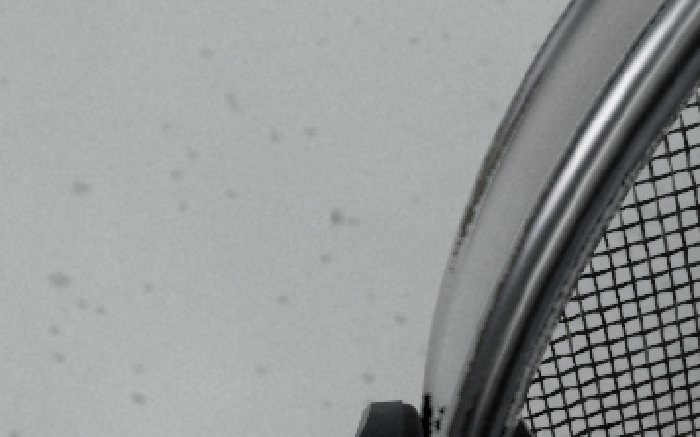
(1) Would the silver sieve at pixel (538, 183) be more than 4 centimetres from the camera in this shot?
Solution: yes
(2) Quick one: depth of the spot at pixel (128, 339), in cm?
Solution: ~27.8 centimetres
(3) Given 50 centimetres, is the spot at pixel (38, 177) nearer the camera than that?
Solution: yes
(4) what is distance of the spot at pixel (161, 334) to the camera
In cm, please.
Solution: ~27.8 centimetres
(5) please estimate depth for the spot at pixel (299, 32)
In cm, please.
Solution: ~30.7 centimetres
